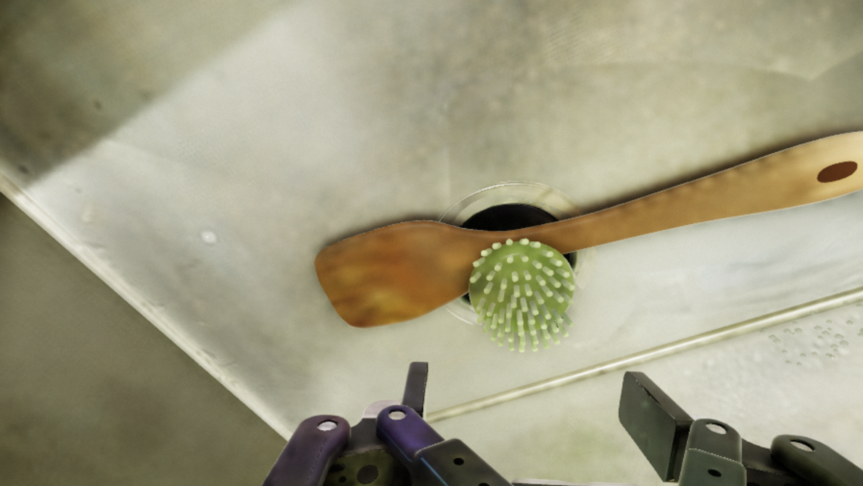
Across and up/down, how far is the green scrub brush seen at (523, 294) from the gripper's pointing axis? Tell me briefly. It's 18 mm right and 12 mm up.
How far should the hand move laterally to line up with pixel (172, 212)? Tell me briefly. Best guess: 210 mm left.
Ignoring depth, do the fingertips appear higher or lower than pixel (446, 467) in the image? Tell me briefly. In the image, the fingertips appear higher than pixel (446, 467).
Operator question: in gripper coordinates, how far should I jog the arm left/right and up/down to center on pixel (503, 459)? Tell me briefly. Move 10 mm right and 115 mm down.
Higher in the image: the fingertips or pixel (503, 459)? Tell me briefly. The fingertips are higher in the image.
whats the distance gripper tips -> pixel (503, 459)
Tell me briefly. Estimated at 154 mm.
